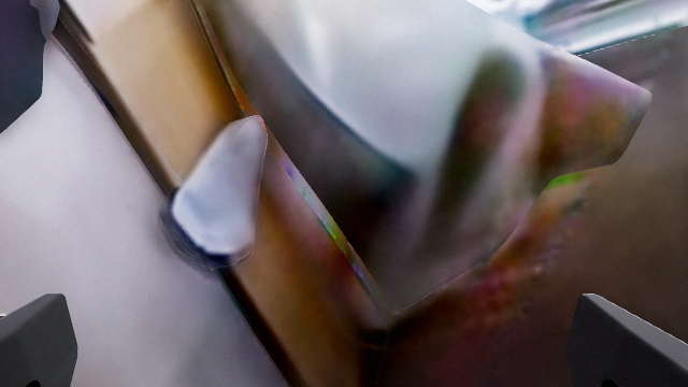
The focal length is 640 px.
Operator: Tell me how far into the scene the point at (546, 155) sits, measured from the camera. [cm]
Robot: Around 74.5 cm.
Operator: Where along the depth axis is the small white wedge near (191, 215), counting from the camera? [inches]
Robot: Around 25.7 in.
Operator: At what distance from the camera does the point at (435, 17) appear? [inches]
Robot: Around 26.8 in.
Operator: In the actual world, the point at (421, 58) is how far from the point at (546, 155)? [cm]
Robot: Around 18.7 cm.
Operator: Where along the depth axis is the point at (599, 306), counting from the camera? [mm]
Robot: Around 105 mm.
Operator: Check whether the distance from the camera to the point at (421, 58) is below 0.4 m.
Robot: No.
